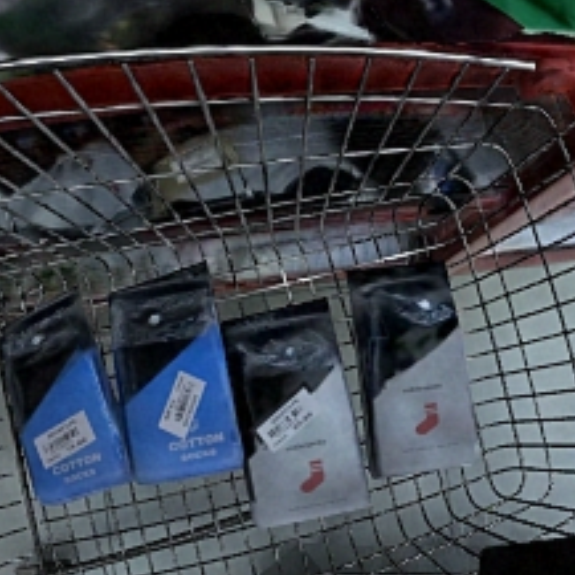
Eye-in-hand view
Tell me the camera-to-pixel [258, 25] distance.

29.6 centimeters

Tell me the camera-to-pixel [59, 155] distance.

58.8 centimeters

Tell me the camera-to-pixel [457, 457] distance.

48.5 centimeters

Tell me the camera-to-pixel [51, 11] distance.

26.8 centimeters

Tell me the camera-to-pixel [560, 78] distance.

34.0 centimeters

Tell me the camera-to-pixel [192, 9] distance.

28.1 centimeters

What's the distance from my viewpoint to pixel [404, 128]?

65.6 centimeters

